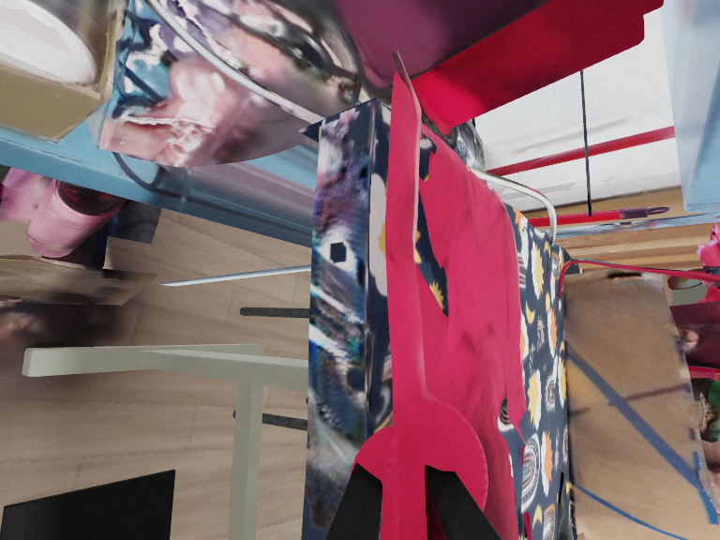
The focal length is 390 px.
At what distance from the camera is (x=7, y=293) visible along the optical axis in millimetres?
561

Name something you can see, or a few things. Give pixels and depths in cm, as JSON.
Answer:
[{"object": "box", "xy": [54, 100], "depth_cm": 18.2}, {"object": "red fabric garment", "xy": [473, 342], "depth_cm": 17.9}]

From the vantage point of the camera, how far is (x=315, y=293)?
14.3 cm

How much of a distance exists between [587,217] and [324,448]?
36.45 inches

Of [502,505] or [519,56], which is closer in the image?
[502,505]

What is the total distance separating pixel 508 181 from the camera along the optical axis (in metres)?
0.226

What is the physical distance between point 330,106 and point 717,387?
353 mm

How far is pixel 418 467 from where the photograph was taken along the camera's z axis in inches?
3.52

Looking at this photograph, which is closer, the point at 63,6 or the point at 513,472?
the point at 63,6

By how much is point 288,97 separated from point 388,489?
205 mm

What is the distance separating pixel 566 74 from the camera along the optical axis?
11.67 inches

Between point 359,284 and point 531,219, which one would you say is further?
point 531,219

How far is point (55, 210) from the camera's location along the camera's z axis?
40.9 centimetres

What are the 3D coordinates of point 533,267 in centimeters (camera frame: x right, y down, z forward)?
(13.8, -0.2, 31.1)

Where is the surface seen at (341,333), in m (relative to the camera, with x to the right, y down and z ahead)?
(-0.006, 0.022, 0.134)

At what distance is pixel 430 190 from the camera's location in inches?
6.01

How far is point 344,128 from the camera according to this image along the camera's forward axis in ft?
0.490

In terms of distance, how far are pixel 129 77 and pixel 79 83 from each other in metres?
0.076
